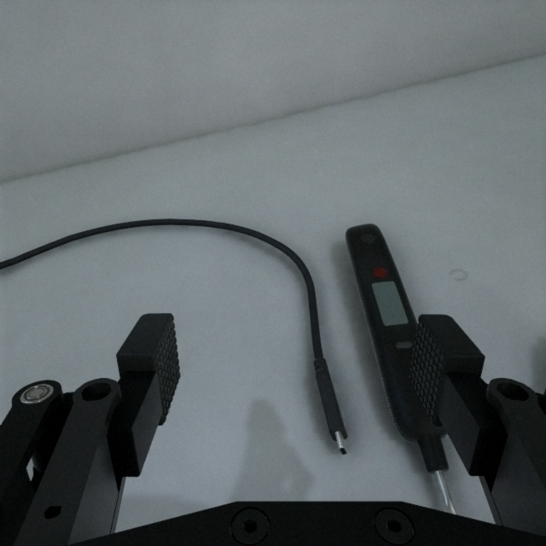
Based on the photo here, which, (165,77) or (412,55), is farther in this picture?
(412,55)

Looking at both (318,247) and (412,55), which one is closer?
(318,247)

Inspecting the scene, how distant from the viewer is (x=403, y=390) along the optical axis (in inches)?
6.77

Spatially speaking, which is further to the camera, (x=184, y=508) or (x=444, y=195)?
(x=444, y=195)

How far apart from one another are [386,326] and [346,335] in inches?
1.07

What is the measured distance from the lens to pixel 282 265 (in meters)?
0.26

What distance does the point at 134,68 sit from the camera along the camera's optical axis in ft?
1.11

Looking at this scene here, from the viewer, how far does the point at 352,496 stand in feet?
0.53

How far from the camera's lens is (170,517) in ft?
0.53

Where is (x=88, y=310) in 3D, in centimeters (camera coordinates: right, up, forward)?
(-11.0, -2.2, 24.3)

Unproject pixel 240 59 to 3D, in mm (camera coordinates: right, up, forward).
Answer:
(-29, 188, 360)

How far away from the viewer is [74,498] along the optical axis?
0.172ft

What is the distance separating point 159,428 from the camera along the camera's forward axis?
0.613 feet

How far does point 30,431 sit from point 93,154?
357 millimetres

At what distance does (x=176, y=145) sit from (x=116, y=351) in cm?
23.0

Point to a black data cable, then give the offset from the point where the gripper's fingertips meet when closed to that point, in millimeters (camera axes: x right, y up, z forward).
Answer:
(334,421), offset (20, -42, 72)

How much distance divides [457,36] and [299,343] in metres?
0.39

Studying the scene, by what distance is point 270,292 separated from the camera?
241 millimetres
